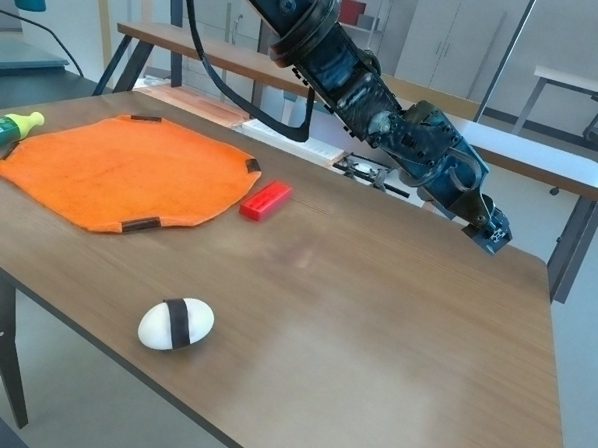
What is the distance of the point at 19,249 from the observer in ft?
1.101

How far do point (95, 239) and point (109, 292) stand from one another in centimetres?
7.8

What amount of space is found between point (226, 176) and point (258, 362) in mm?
301

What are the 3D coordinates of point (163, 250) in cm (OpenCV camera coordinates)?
(-13.7, 2.7, 37.1)

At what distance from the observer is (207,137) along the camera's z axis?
2.047ft

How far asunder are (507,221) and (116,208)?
1.281 feet

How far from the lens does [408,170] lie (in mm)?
276

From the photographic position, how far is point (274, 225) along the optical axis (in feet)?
1.462

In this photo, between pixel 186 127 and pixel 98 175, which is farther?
pixel 186 127

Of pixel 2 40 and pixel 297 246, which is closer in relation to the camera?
pixel 297 246

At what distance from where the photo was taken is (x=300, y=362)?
11.60 inches

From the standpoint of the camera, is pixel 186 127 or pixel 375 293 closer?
pixel 375 293

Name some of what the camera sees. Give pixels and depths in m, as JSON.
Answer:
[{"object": "white toy food", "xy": [160, 327], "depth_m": 0.261}, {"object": "yellow green bottle", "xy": [15, 131], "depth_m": 0.473}, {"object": "red block", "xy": [276, 190], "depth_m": 0.487}, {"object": "orange cloth", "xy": [137, 157], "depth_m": 0.515}]

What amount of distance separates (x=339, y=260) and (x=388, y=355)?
0.126 metres

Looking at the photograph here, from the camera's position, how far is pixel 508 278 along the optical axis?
0.451 meters

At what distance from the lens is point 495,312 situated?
0.393 metres

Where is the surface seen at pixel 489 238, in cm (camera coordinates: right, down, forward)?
(15.1, 1.1, 29.0)

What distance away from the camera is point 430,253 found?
0.462 m
